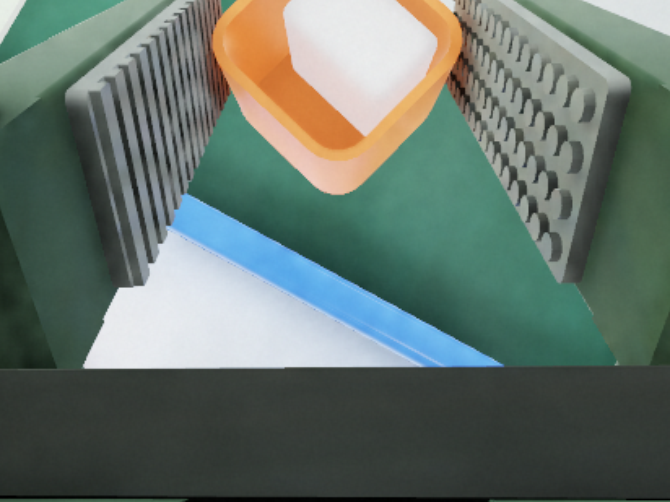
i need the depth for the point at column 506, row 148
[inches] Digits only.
3.1
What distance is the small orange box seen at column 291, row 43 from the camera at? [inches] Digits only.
4.2
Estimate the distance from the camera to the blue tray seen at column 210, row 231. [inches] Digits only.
6.6
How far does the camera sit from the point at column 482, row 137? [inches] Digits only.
3.4
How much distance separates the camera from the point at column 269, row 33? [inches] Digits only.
4.3
